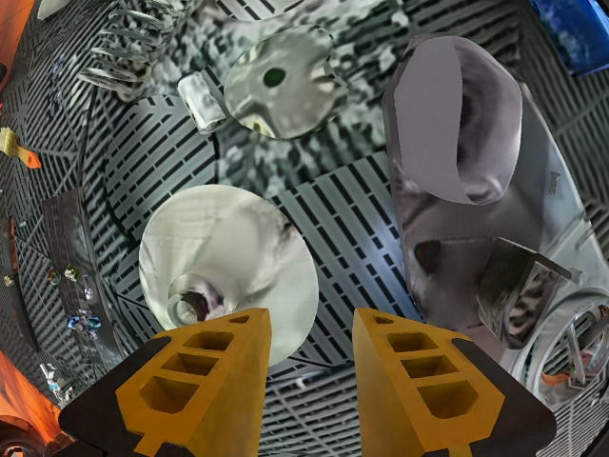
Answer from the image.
How much should the claw move across and up or down to aim at the round metal plate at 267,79?
A) left by 34 millimetres, then down by 82 millimetres
B) right by 34 millimetres, then down by 82 millimetres
C) right by 34 millimetres, then up by 82 millimetres
D) left by 34 millimetres, then up by 82 millimetres

D

how far do the fingers have to go forward to get to the steel bushing
A) 76 millimetres
B) 143 millimetres

B

How far left/right must the TCP travel to sit in line with the coil spring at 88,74?
A) left by 215 millimetres
B) right by 215 millimetres

A

depth from camera for the coil spring
A) 649 millimetres
B) 188 millimetres
C) 350 millimetres
D) 102 millimetres

B

Along the approach direction, how far must the gripper still advance to reach the round metal plate?
A) 389 millimetres
B) 142 millimetres
C) 235 millimetres
D) 643 millimetres

B

The steel bushing, relative to the gripper: left side or right side?
A) right
B) left

B

What move in the plane at right angles to the fingers makes the tool tip face the spot at 397,193 head-on?
A) right by 55 millimetres, then up by 8 millimetres
B) left by 55 millimetres, then up by 8 millimetres

A

Right or left: which way to slide the gripper toward the spot at 441,108?
A) left
B) right

B

